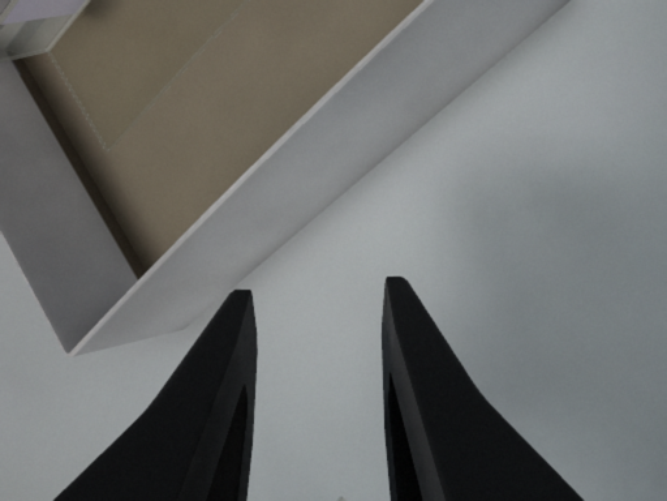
### What's the sideways correction so the jaws line up with the point at 22,210? Tell me briefly.
10.4 centimeters to the left, roughly.

### How far ahead of the fingertips is the point at 22,210, measured along the gripper's pointing direction? Tell me briefly.
Approximately 10.0 centimeters.

### Right or left: which way to slide the gripper toward the point at 145,234? Tell me briefly.
Left, I think.

### Fingertips to the point at 16,182: how far? Tell me briefly.
16.7 centimeters, roughly.

### how far do I still have to push forward to be even with the point at 145,234
Tell me briefly.
The point at 145,234: 11.6 centimeters.

